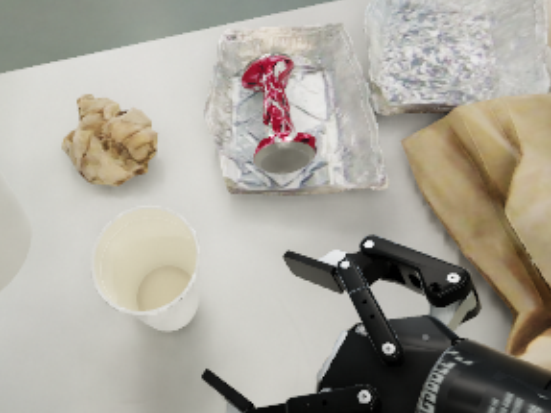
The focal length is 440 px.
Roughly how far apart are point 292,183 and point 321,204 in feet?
0.107

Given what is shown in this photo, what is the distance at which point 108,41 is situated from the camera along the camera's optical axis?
1.565 meters

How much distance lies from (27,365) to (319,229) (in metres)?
0.283

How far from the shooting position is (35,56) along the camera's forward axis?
1516 mm

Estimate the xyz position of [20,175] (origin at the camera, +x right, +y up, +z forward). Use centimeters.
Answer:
(-29.1, 3.2, 43.7)

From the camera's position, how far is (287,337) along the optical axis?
390 mm

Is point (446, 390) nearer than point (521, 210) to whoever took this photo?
Yes

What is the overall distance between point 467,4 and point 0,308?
0.598 metres

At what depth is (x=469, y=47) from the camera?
52.6 cm

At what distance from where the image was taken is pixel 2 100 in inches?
19.05

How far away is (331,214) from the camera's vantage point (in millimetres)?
441

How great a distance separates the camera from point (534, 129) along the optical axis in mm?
438

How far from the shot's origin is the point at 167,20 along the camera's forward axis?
1627mm

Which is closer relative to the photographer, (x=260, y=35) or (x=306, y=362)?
(x=306, y=362)

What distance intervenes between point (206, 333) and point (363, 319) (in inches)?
6.70

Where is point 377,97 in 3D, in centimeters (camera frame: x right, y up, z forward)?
(9.4, 11.8, 48.3)

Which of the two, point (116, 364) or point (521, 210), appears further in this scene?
point (521, 210)

